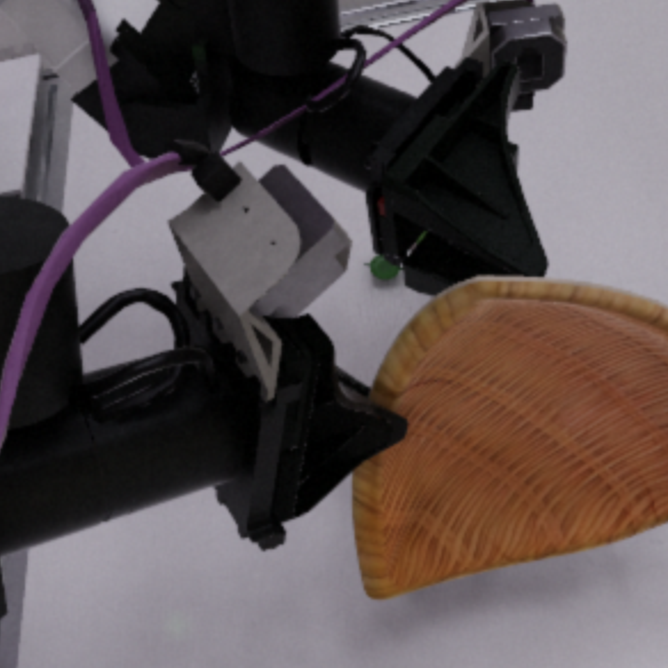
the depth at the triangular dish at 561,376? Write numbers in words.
Twenty inches.

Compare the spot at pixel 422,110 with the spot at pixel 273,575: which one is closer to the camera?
The spot at pixel 422,110.

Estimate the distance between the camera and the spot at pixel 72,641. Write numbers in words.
Twenty-five inches.

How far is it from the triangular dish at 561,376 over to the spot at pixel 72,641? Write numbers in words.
Thirteen inches.

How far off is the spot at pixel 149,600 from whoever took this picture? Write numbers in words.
Twenty-six inches.

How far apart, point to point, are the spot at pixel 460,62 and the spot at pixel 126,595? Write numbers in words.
Fifteen inches.

